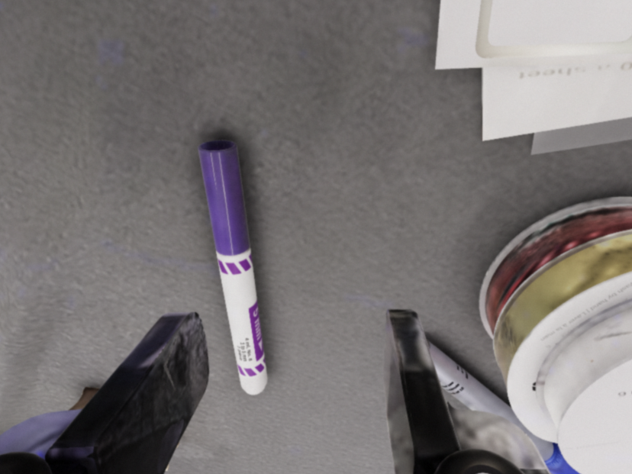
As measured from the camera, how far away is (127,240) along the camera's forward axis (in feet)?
0.601

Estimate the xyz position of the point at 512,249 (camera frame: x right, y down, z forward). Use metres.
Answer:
(0.086, 0.005, 0.159)

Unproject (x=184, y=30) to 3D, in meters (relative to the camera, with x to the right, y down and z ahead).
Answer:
(-0.045, -0.071, 0.133)

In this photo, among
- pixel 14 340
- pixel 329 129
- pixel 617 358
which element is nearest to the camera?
pixel 617 358

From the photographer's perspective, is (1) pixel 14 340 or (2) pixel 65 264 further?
(1) pixel 14 340

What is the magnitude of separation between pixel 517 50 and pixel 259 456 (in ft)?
0.920

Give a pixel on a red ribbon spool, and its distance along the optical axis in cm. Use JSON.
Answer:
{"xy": [532, 242], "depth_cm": 15.0}

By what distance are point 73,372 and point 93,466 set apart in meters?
0.221

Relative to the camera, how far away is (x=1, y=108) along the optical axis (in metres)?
0.155

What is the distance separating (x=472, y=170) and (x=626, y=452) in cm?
11.2

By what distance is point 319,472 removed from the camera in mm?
271

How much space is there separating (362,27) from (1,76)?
0.441ft

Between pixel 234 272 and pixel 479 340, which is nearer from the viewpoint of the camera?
pixel 234 272

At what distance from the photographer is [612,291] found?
11.3 cm

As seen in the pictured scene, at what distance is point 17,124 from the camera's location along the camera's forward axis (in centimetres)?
15.9

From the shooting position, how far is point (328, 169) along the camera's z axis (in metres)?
0.153

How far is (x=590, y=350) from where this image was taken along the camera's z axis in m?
0.115

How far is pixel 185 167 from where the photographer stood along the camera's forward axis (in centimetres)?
16.0
